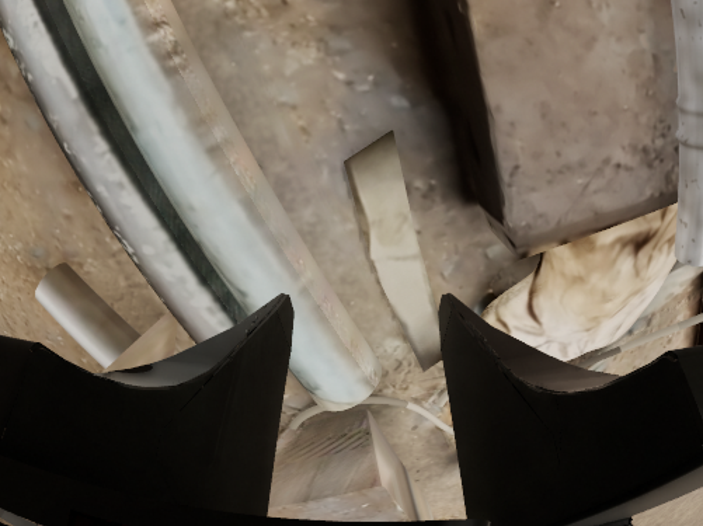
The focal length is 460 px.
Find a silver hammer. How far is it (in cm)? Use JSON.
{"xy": [700, 136], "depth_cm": 19.2}
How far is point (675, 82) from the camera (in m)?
0.21
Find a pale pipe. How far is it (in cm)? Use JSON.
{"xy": [146, 91], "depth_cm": 17.3}
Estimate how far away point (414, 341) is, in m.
0.29
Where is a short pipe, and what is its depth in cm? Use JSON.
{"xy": [115, 355], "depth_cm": 21.2}
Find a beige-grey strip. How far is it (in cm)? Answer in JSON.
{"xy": [375, 163], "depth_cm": 24.7}
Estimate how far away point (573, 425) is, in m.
0.05
